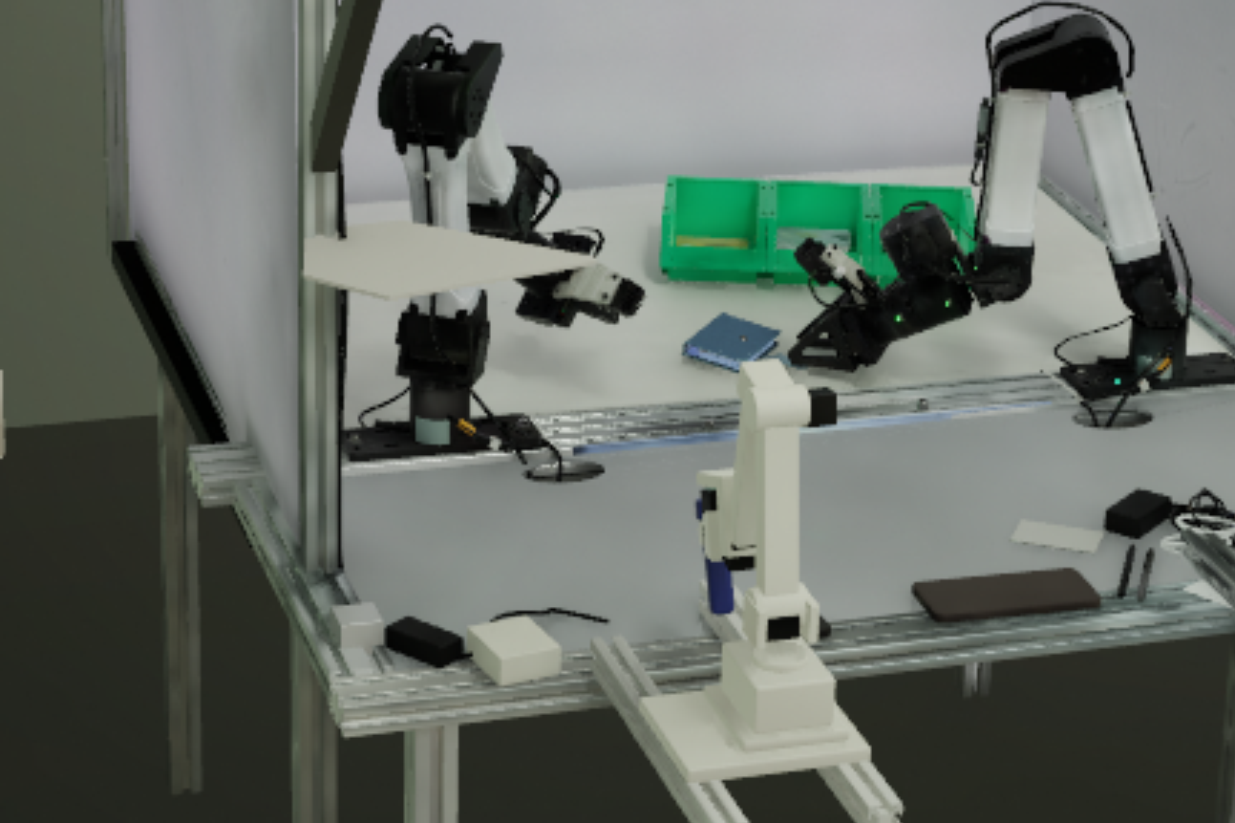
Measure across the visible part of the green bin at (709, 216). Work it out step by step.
True size ≈ 12.2 cm
Edge pixels: (662, 227), (767, 231)
Size in pixels = sqrt((767 - 662)^2 + (231 - 227)^2) = 105 px
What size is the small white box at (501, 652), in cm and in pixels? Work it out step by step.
True size ≈ 8.2 cm
Edge pixels: (469, 659), (555, 642)
Size in pixels = sqrt((555 - 469)^2 + (659 - 642)^2) = 88 px
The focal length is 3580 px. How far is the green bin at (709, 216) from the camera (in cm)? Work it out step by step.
Depth = focal length * true size / size in pixels = 3580 * 12.2 / 105 = 416.0 cm
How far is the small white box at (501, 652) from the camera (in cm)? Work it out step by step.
Depth = focal length * true size / size in pixels = 3580 * 8.2 / 88 = 333.6 cm
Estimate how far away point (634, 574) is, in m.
3.388
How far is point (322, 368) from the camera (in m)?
3.301
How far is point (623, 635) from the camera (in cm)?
326.5
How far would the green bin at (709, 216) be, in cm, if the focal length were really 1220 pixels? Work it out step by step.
Depth = focal length * true size / size in pixels = 1220 * 12.2 / 105 = 141.8 cm
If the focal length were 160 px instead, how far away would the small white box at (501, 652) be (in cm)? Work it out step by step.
Depth = focal length * true size / size in pixels = 160 * 8.2 / 88 = 14.9 cm
